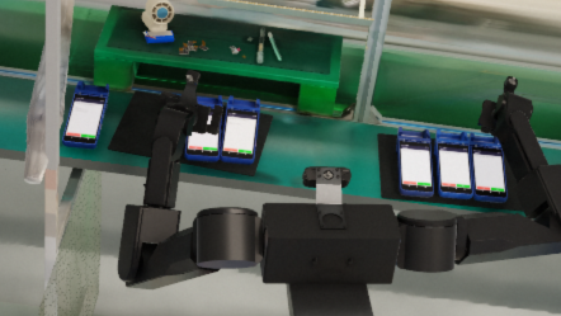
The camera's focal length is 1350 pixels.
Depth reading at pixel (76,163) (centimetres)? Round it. approximately 314cm
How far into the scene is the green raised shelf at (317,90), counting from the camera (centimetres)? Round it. approximately 333cm
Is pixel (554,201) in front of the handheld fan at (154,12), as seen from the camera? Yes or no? yes
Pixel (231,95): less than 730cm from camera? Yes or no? yes
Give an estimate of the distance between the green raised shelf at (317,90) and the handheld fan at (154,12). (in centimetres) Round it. approximately 45cm
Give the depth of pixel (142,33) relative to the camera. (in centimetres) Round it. approximately 341cm
